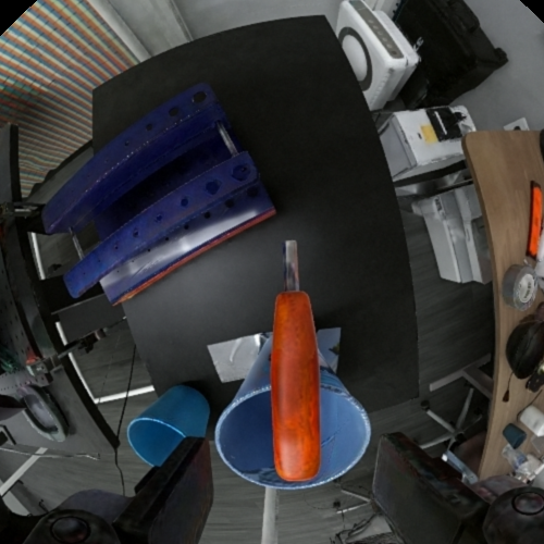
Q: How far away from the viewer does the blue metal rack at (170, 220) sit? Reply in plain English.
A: The camera sees the blue metal rack at (170, 220) at a depth of 16.6 cm.
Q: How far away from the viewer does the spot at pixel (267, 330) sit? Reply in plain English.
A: The camera sees the spot at pixel (267, 330) at a depth of 25.5 cm.
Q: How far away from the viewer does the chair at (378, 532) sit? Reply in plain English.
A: The camera sees the chair at (378, 532) at a depth of 89.7 cm.
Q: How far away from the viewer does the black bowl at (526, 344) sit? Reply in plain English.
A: The camera sees the black bowl at (526, 344) at a depth of 47.6 cm.
